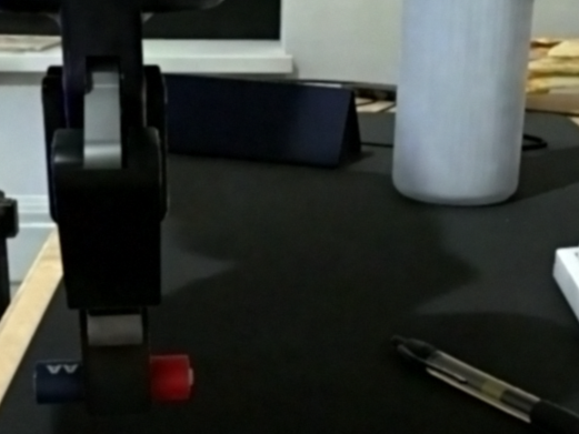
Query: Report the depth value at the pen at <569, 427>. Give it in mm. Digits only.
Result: 414
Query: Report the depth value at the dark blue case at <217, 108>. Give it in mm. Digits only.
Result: 884
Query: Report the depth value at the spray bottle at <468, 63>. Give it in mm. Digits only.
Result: 717
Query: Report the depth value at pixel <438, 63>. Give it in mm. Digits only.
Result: 722
